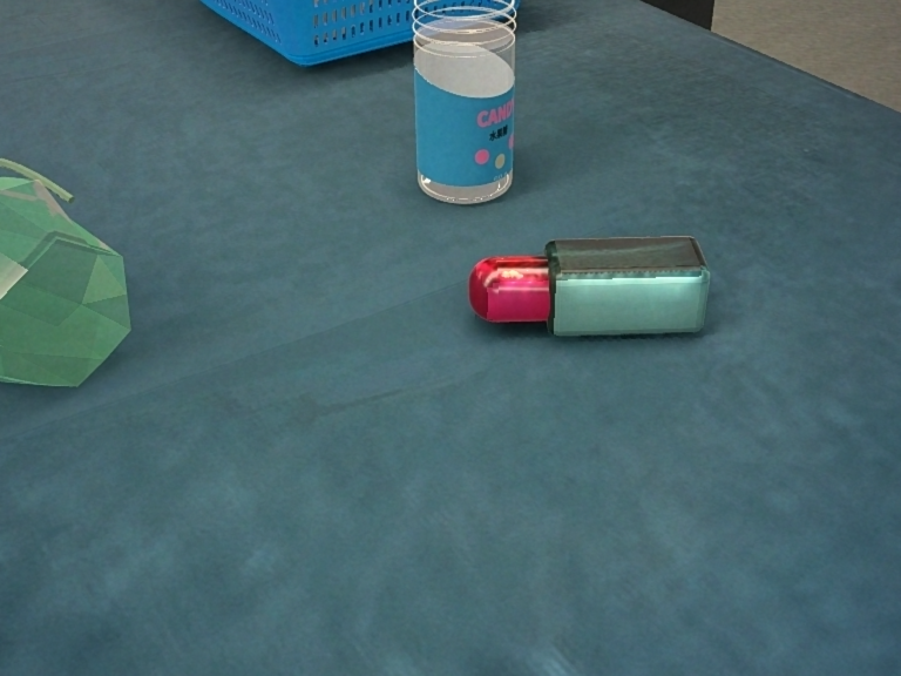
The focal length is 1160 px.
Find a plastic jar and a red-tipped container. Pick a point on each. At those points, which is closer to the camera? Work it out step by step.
Plastic jar: pixel (462, 76), depth ≈ 60.4 cm
Red-tipped container: pixel (630, 304), depth ≈ 53.1 cm
Depths: 53.1 < 60.4
Answer: red-tipped container
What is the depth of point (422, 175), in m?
0.65
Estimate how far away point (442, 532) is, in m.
0.44
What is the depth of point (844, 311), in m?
0.56
